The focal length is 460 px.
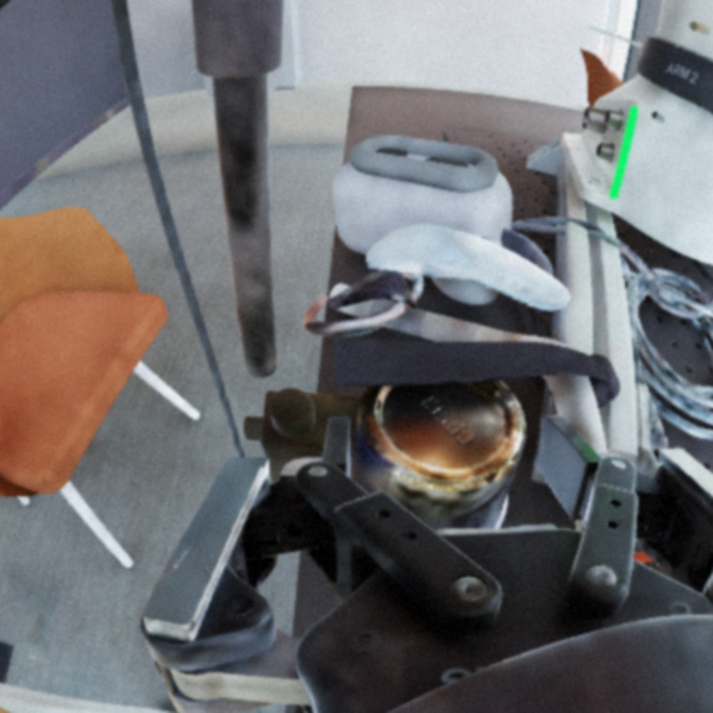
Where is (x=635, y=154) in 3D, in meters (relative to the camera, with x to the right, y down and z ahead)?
(0.201, -0.150, 0.270)

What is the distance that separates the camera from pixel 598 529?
0.268 ft

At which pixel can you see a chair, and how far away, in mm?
[53, 292], 989 mm

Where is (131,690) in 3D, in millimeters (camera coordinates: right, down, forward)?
(-495, 726, 734)

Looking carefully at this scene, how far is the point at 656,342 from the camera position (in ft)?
0.91

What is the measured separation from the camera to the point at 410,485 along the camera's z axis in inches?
5.48

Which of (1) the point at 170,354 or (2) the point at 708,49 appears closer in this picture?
(2) the point at 708,49

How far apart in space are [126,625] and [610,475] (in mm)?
1113

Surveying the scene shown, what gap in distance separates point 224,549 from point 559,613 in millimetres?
64

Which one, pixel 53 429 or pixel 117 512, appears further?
pixel 117 512

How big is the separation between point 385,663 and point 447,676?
10 mm

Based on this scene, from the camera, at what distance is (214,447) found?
1197mm

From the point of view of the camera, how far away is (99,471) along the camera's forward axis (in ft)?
3.70

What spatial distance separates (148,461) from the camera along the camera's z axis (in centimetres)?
116.0

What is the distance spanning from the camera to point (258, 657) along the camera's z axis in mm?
67

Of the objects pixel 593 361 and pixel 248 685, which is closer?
pixel 248 685

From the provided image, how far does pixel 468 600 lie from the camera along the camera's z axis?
66mm

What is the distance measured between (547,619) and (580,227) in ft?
0.98

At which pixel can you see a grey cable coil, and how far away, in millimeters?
[642, 285], 282 millimeters
